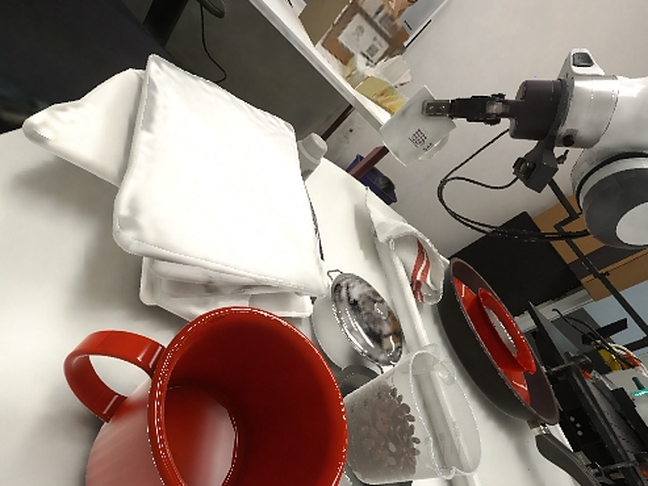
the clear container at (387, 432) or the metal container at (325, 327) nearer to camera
The clear container.
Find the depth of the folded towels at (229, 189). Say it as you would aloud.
Twenty-two centimetres.
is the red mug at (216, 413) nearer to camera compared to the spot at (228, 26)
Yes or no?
Yes.
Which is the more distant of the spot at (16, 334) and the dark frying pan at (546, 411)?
The dark frying pan at (546, 411).
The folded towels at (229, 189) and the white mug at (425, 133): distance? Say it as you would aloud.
Thirty-seven centimetres.
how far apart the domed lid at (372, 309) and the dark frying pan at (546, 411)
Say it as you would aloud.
Forty-five centimetres.
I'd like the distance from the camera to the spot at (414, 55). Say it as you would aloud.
One hundred seventy-six centimetres.
